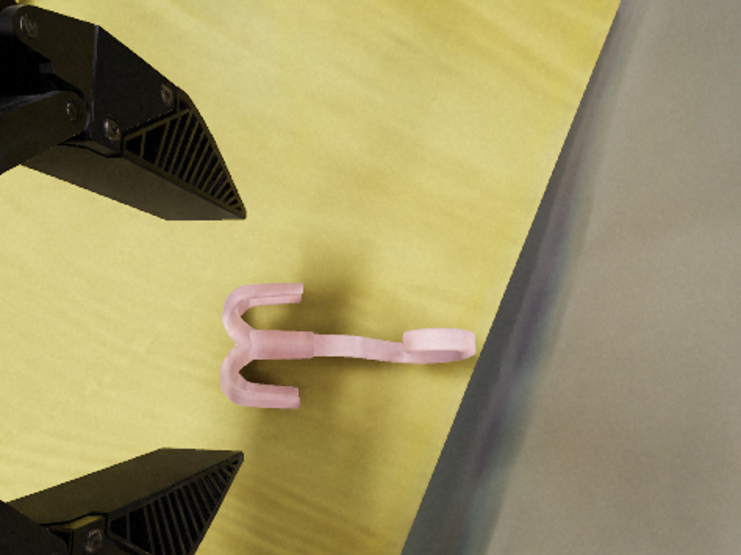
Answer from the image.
[request] Should the jaws be shifted right to match up with point [380, 30]?
[reply] yep
[request] Q: lateral offset of point [361, 346] from the end effector's fingertips.
[reply] Roughly 1.1 inches to the right for point [361, 346].
[request] How far ahead of the fingertips is the pink hook seen at [246, 341], measured along the gripper's pointing direction?
[reply] That'd be 2.2 inches.
[request] Fingertips to point [305, 150], what's the distance?
[reply] I'd put it at 5.3 inches.
